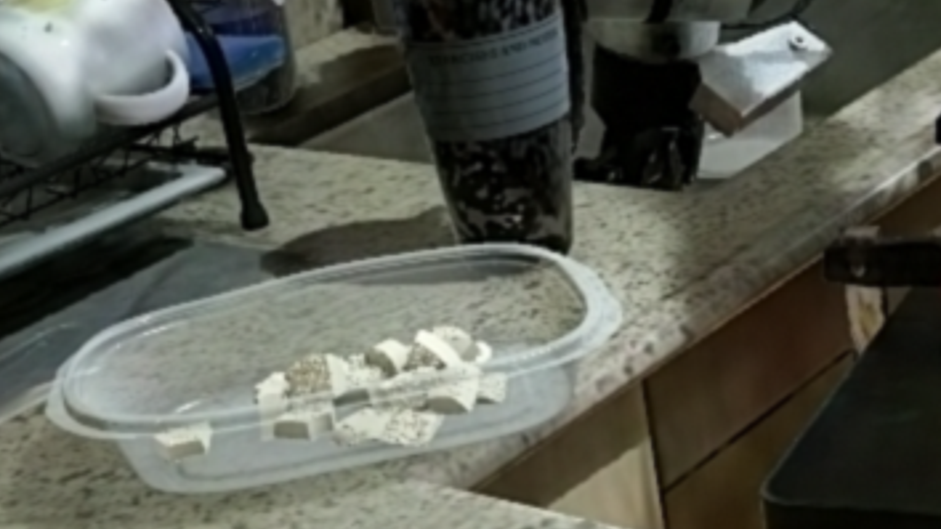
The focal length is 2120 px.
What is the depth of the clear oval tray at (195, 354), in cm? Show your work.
Real size ≈ 25.4 cm
Edges: (59, 425), (621, 309)
Size in pixels = √((621 − 59)² + (425 − 309)²) = 574 px
Depth = focal length × real size ÷ size in pixels = 2120 × 25.4 ÷ 574 = 93.8 cm
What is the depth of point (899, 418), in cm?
94.0
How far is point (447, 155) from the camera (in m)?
1.107
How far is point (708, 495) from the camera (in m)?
1.155
